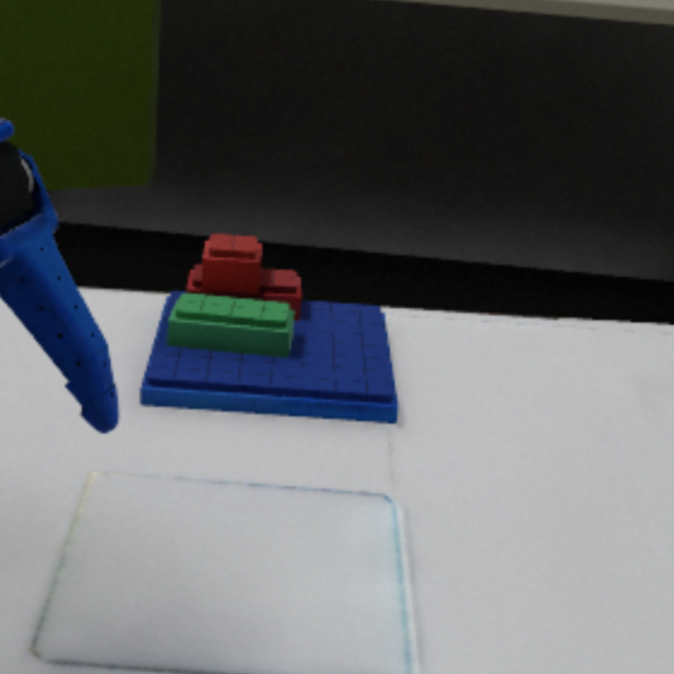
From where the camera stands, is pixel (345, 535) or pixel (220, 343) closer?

pixel (345, 535)

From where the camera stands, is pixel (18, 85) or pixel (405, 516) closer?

pixel (405, 516)

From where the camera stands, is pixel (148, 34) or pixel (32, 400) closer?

pixel (32, 400)

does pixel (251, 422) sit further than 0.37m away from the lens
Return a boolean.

true

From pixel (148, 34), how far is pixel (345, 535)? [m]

0.995m

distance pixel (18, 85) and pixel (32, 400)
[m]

0.826m

